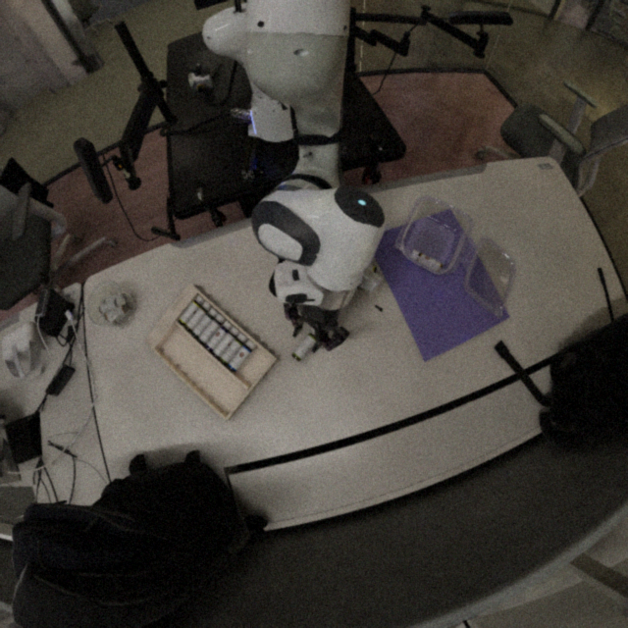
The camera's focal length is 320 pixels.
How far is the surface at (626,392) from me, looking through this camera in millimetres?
approx. 370 mm

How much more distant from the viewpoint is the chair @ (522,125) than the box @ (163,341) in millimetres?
approx. 487 mm

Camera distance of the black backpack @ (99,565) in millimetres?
approx. 265 mm

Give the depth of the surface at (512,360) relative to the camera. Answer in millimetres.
approx. 673 mm

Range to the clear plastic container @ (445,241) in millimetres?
approx. 757 mm

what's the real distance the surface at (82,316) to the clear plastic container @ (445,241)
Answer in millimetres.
approx. 1020 mm

